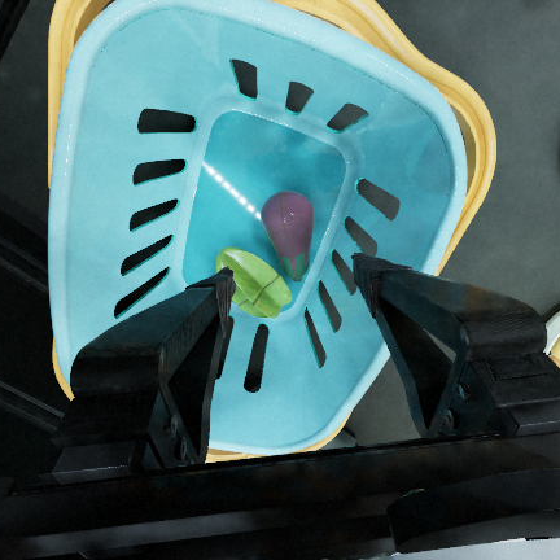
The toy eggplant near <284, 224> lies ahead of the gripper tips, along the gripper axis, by 9 cm.
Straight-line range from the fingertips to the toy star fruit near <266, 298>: 13 cm.
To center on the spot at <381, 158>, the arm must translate right.
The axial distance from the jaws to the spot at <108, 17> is 3 cm.
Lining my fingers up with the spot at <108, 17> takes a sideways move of 6 cm to the left.
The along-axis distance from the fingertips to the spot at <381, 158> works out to 9 cm.
